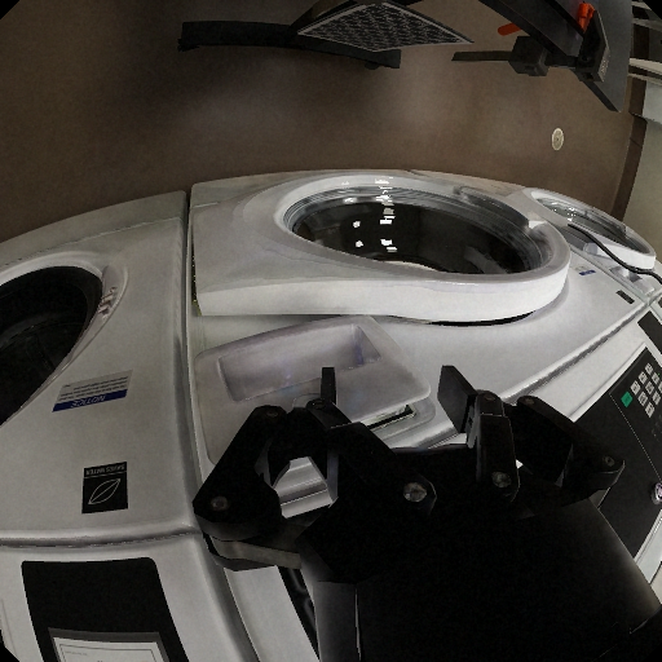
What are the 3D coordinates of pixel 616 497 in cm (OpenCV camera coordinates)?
(22.0, 12.8, 14.5)

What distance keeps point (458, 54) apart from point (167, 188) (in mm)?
792

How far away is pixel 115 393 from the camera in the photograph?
0.684 feet

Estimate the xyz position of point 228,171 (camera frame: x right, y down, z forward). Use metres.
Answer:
(-0.297, -0.462, 0.792)

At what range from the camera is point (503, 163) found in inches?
44.13

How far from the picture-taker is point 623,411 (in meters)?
0.198

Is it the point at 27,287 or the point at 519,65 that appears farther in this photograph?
the point at 27,287

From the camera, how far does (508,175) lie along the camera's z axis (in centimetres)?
117.1

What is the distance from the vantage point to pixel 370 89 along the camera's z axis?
0.772m

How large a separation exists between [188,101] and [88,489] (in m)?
0.891

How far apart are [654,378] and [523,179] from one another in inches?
54.59

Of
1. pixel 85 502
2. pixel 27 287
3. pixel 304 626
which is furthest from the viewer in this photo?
pixel 27 287

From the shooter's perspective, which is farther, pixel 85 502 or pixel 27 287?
pixel 27 287

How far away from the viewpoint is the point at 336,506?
74 mm

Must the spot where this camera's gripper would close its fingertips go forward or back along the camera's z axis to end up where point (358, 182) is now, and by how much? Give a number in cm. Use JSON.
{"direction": "forward", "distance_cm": 41.7}

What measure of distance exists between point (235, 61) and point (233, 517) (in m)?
0.964

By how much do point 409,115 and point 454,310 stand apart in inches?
37.22

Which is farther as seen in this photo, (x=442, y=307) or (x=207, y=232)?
(x=207, y=232)

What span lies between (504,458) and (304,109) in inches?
38.26

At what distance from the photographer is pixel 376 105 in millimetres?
813

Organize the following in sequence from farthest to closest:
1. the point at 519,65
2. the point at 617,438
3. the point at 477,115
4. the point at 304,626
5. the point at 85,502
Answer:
1. the point at 477,115
2. the point at 519,65
3. the point at 617,438
4. the point at 85,502
5. the point at 304,626

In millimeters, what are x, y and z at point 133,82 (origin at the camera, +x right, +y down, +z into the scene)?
(-516, -652, 518)

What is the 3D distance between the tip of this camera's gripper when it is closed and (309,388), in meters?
0.044

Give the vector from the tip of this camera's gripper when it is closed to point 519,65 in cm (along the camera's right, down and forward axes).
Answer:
(17.4, -31.6, 3.6)

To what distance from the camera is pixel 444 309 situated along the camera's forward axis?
26.6 cm

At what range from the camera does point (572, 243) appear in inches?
19.95

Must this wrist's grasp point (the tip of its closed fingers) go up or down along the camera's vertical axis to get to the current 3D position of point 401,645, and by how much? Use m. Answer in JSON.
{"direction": "down", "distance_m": 0.017}
